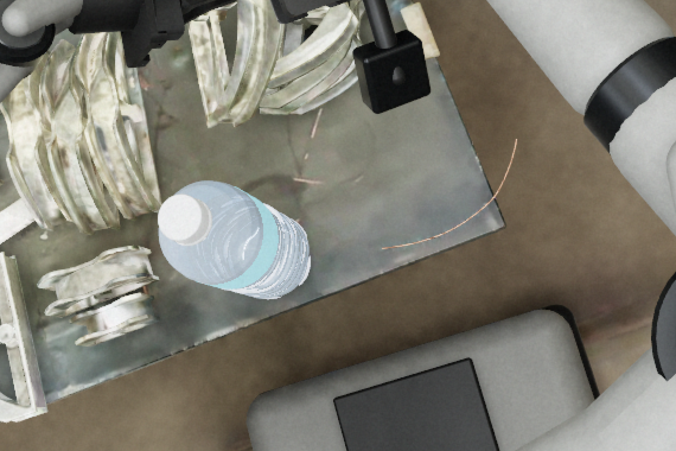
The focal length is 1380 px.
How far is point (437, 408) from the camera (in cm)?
185.6
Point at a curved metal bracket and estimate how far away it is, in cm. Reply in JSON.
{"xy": [126, 134], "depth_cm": 121.4}
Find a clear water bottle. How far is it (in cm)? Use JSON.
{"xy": [253, 233], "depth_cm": 102.9}
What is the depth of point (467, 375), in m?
1.857
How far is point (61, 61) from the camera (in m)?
1.273
